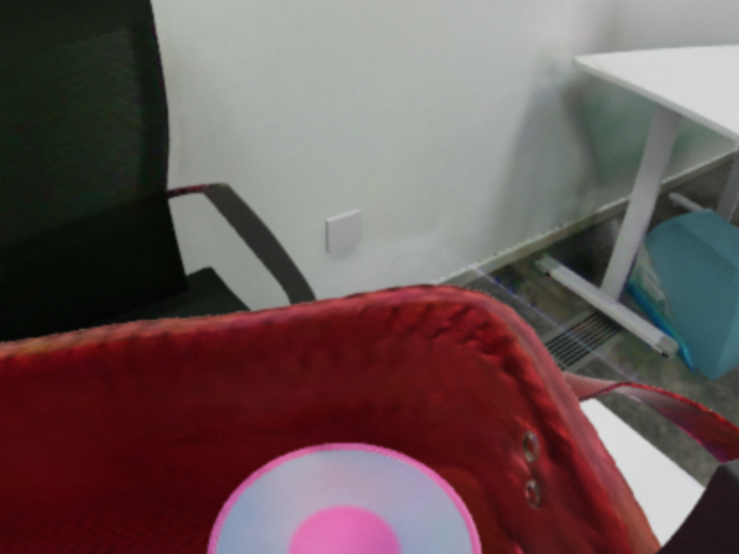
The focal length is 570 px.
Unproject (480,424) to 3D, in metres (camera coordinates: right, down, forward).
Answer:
(0.049, 0.064, 0.238)

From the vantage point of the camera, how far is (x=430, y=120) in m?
1.263

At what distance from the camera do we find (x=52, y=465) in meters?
0.211

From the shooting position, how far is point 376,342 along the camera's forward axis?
22.5cm

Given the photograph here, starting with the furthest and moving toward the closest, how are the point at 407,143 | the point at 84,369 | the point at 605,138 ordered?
the point at 605,138 → the point at 407,143 → the point at 84,369

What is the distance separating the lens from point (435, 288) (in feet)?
0.732

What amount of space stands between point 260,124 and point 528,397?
0.919m

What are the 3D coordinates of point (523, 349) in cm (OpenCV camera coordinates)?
(5.8, 2.7, 20.5)

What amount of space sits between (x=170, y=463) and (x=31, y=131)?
2.076ft

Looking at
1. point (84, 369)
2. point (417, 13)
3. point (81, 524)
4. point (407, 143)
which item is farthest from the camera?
point (407, 143)

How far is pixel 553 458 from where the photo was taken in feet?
0.609

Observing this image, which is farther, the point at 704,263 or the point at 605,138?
the point at 605,138

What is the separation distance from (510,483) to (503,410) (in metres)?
0.032

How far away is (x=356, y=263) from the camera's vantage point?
1374 millimetres

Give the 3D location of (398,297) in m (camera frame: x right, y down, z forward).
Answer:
(0.011, 0.008, 0.221)

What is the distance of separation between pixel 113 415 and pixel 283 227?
990 mm

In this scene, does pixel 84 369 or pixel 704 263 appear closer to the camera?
pixel 84 369

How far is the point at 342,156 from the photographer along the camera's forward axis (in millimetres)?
1174

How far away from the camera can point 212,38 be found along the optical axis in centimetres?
87.2

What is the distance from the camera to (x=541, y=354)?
196 mm

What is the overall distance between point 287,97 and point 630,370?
1112 millimetres

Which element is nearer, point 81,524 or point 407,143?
point 81,524

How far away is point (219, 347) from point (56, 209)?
61.3cm
